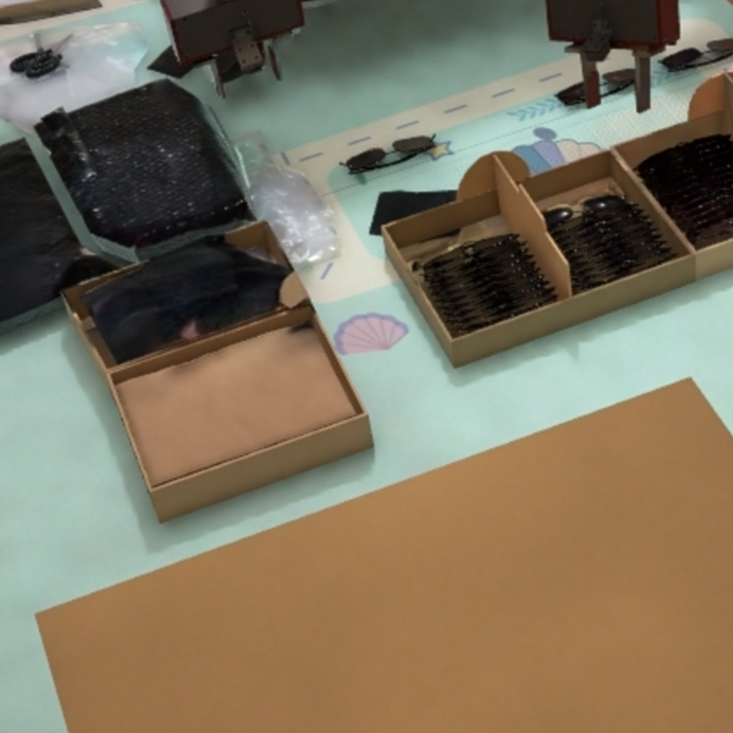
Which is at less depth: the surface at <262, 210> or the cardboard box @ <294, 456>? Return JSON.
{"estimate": "cardboard box @ <294, 456>"}
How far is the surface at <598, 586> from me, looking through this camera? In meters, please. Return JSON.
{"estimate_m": 1.17}
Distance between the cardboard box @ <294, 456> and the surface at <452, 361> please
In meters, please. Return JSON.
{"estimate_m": 0.23}
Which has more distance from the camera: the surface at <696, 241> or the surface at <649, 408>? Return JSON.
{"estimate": "surface at <696, 241>"}
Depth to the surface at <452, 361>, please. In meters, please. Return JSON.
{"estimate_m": 2.13}
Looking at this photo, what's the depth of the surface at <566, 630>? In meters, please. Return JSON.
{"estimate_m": 1.15}
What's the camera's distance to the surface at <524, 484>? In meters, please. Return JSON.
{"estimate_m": 1.23}
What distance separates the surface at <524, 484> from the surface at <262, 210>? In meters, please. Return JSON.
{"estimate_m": 1.20}
